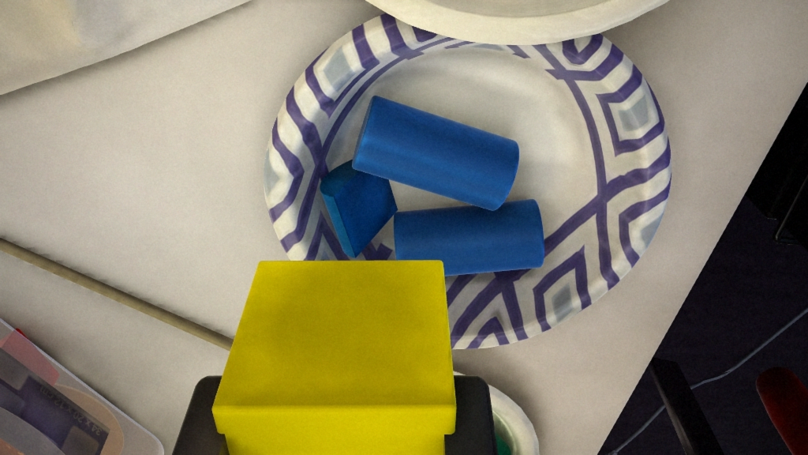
the blue cylinder seen at (451, 152) lateral displacement from the jaws: 3cm right.
the wooden stick seen at (37, 261) left or right of hand: Left.
tool tip to the wooden stick seen at (37, 261) along axis: 17cm.
TCP advance needed to reach the blue cylinder seen at (451, 152): 14cm.
